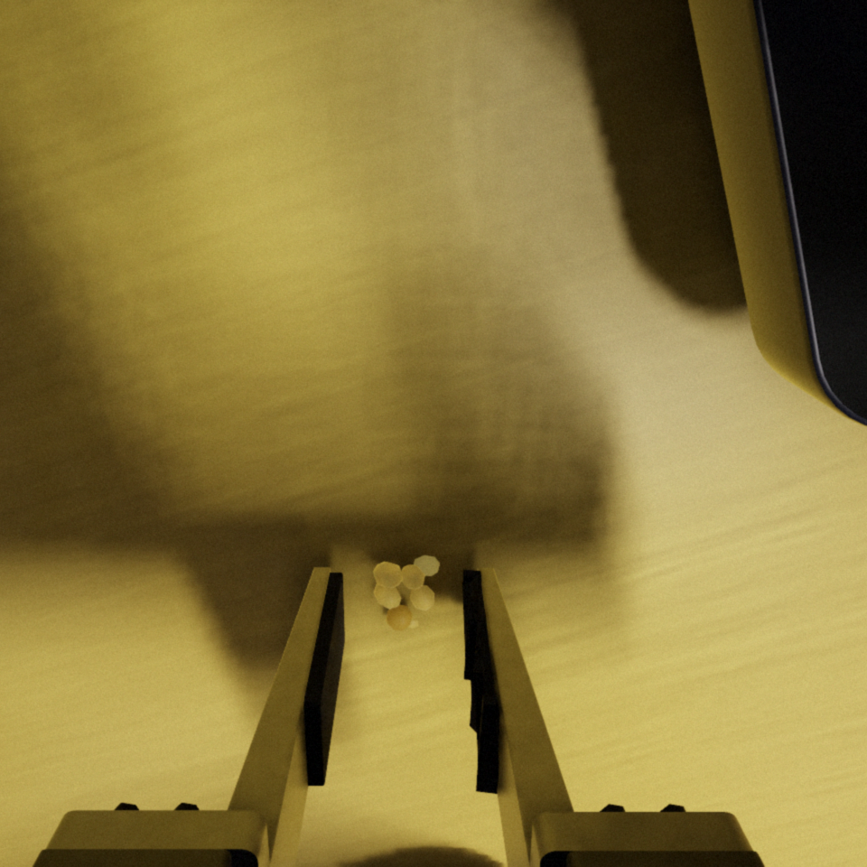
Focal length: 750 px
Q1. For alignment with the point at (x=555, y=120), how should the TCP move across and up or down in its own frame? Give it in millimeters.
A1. 31 mm right, 108 mm up

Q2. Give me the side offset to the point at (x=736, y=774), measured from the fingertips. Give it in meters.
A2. 0.095 m right

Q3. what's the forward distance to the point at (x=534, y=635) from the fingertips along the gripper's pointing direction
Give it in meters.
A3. around 0.014 m

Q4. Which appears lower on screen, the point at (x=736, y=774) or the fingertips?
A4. the point at (x=736, y=774)

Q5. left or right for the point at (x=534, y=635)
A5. right

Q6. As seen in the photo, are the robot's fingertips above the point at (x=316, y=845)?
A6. yes

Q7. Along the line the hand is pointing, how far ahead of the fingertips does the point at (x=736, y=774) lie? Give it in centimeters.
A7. around 1.6 cm

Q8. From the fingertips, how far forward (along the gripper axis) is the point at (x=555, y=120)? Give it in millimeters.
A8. around 7 mm

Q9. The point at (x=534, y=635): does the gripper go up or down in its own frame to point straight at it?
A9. down

